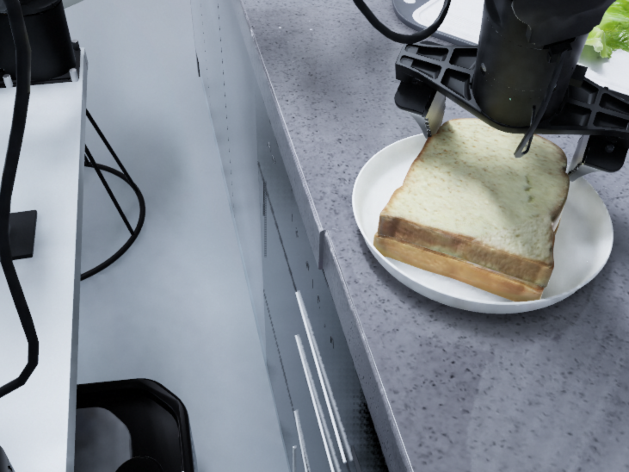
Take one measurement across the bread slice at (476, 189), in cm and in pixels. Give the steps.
Real size ≈ 10.6 cm
Endpoints: (409, 168), (560, 217)
Size in pixels = √((560 − 409)² + (217 − 168)²) = 159 px
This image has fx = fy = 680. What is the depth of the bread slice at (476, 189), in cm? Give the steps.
Distance = focal length × real size ÷ size in pixels = 680 × 10.6 ÷ 159 = 45.3 cm
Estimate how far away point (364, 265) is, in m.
0.456
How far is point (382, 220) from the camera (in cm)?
43.9
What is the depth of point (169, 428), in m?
1.022
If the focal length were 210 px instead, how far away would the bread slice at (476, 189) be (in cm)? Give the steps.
Distance = focal length × real size ÷ size in pixels = 210 × 10.6 ÷ 159 = 14.0 cm
